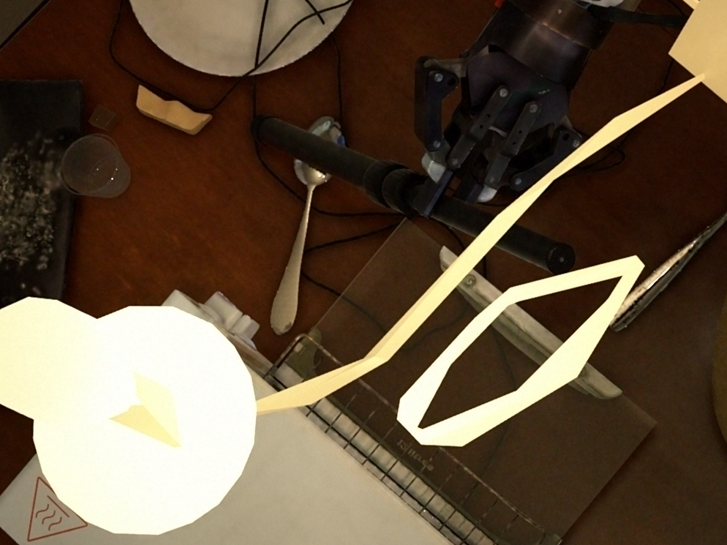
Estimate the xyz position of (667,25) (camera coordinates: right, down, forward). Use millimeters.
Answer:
(188, -153, 1112)

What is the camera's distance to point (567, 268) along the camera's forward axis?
42.39 inches

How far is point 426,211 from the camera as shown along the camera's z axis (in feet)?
4.02

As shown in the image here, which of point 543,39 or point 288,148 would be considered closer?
point 543,39

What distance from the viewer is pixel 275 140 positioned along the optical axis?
1521 mm

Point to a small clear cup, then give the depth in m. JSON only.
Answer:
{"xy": [83, 163], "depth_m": 1.596}

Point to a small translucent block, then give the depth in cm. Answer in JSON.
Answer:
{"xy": [107, 117], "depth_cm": 161.8}

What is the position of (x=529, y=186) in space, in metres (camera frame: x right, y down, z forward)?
(0.142, -0.073, 1.534)

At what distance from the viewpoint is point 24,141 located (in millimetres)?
1625

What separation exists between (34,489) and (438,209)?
1.285 feet

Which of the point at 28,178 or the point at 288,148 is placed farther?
the point at 28,178

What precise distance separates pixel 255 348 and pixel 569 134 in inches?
15.37

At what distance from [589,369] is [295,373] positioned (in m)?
0.25

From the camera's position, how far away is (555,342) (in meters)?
1.48

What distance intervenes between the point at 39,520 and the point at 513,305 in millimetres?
425

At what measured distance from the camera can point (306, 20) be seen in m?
1.61

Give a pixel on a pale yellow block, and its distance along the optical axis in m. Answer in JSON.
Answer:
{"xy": [174, 113], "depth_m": 1.605}

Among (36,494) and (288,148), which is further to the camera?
(288,148)

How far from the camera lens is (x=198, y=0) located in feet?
5.37

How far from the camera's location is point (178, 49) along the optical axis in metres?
1.61

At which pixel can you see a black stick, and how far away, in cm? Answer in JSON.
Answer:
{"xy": [399, 183], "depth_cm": 127.4}

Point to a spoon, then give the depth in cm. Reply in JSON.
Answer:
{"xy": [633, 311], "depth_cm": 151.2}
